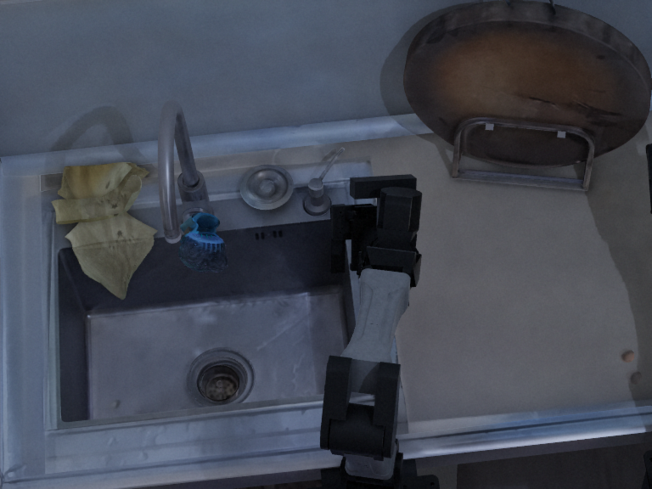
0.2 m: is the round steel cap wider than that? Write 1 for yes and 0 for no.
0
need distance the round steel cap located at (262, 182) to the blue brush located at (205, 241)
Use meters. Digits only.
0.18
